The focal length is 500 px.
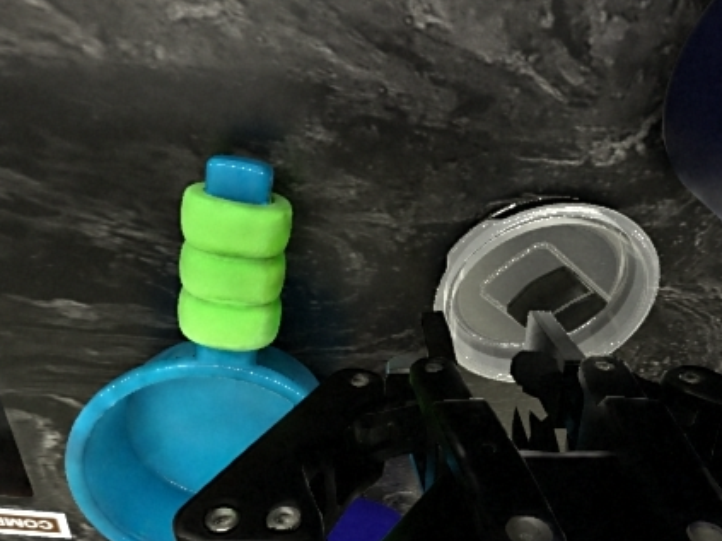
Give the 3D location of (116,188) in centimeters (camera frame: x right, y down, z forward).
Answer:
(-8.9, -2.8, 19.5)

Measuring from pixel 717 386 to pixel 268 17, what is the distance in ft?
0.520

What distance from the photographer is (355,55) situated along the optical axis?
0.169 m

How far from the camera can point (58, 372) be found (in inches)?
9.81

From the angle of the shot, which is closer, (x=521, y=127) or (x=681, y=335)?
(x=521, y=127)

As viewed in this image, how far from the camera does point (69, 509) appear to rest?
320 mm

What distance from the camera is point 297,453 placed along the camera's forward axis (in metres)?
0.092

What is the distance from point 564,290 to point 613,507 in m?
0.139

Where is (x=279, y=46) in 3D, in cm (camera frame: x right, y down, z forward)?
(-2.5, -6.8, 16.8)

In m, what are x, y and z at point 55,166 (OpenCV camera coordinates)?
(-0.108, -0.035, 0.191)

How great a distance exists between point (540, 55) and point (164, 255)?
15.6cm

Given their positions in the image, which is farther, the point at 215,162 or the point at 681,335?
the point at 681,335

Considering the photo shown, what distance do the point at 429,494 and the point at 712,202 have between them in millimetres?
131

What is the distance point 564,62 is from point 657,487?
0.140 metres

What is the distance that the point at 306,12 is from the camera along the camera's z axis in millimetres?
163

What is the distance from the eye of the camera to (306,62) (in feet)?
0.560

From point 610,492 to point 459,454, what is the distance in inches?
1.07

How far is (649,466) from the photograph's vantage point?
0.078 m

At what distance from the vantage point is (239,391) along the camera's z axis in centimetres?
24.0

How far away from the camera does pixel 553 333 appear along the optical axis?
0.145 metres
